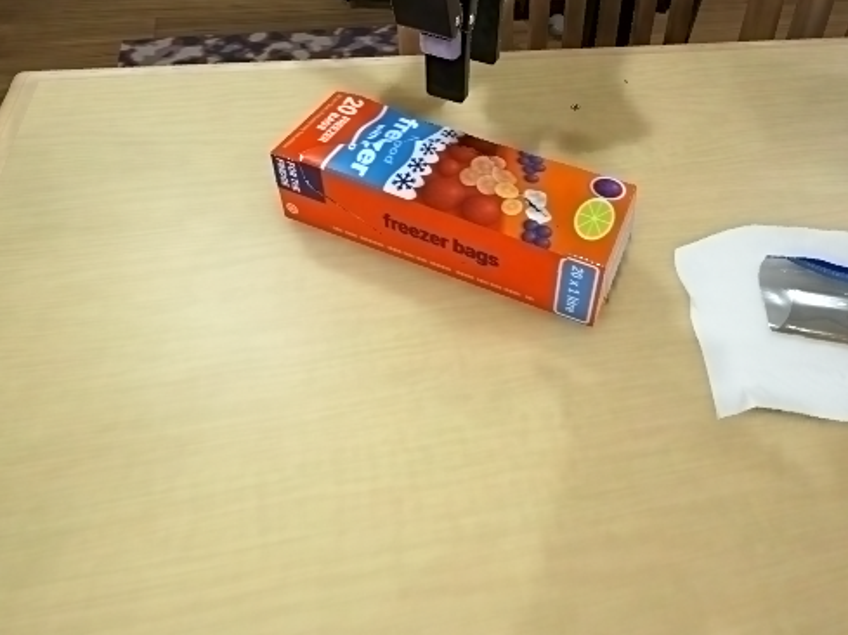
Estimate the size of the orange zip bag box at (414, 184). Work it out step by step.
Real size ≈ 21.8 cm
Opposite edges: (286, 138), (620, 258)
Apparent size = √((620 − 286)² + (258 − 138)²) = 355 px
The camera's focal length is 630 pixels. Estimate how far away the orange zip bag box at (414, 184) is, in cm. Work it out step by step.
Depth = focal length × real size / apparent size = 630 × 21.8 / 355 = 38.7 cm
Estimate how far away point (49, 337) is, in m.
0.347
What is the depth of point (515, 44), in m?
2.119
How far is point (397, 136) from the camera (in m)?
0.401
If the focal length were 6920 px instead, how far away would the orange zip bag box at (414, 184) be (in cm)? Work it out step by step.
Depth = focal length × real size / apparent size = 6920 × 21.8 / 355 = 424.9 cm
